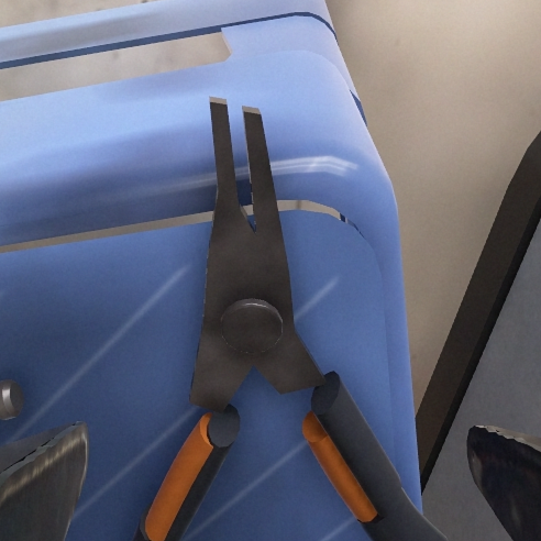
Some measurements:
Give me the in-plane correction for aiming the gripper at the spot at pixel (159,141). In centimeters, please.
left by 2.2, up by 5.0
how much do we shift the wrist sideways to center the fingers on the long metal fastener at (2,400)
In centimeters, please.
left by 5.3
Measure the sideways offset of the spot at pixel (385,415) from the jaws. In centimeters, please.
right by 2.7
